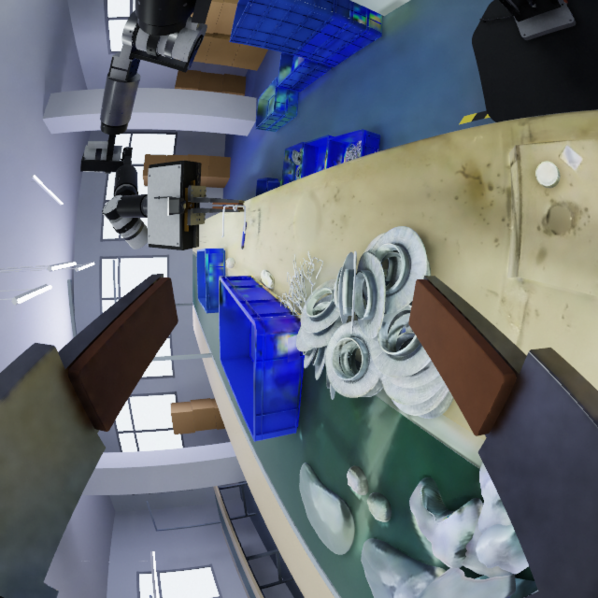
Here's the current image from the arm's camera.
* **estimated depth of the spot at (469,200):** 322 millimetres
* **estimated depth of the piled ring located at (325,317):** 580 millimetres
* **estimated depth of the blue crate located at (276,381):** 767 millimetres
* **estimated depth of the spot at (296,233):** 809 millimetres
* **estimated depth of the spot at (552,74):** 380 millimetres
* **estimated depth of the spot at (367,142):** 1449 millimetres
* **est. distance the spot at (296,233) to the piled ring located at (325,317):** 320 millimetres
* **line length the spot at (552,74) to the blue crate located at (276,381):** 1076 millimetres
